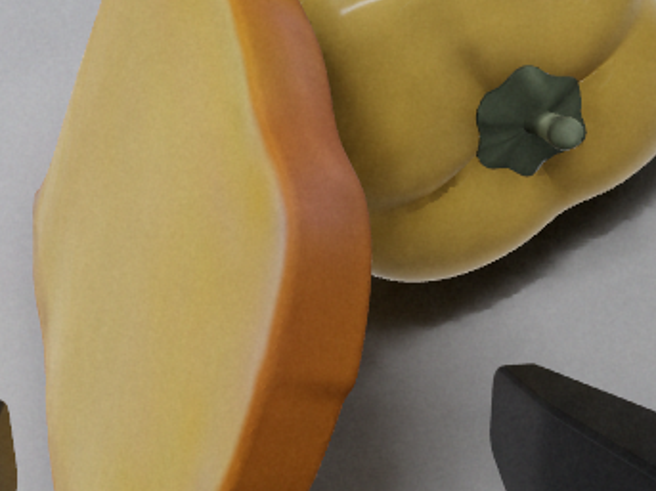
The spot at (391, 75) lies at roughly 6.1 inches from the camera.
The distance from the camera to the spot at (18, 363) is 9.4 inches.
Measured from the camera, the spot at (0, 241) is 10.6 inches away.
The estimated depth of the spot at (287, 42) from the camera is 5.6 inches.
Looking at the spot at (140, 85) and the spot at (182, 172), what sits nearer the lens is the spot at (182, 172).
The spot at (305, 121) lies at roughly 5.3 inches from the camera.
